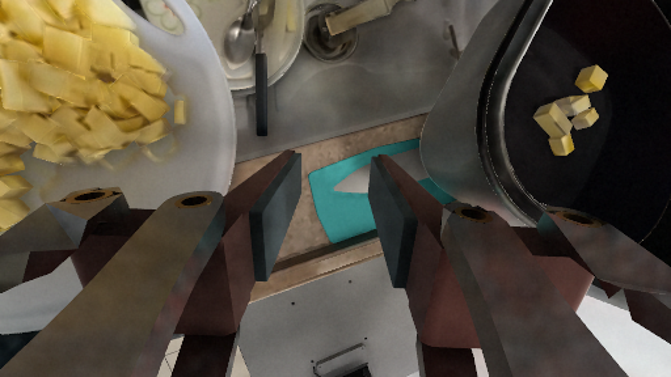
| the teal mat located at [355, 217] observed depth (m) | 0.26 |
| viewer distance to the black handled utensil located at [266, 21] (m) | 0.31 |
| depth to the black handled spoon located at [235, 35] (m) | 0.32 |
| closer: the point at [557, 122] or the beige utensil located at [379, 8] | point at [557, 122] |
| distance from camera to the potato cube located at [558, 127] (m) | 0.24 |
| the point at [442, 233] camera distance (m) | 0.04 |
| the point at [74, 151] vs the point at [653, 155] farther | point at [653, 155] |
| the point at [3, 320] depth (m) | 0.19 |
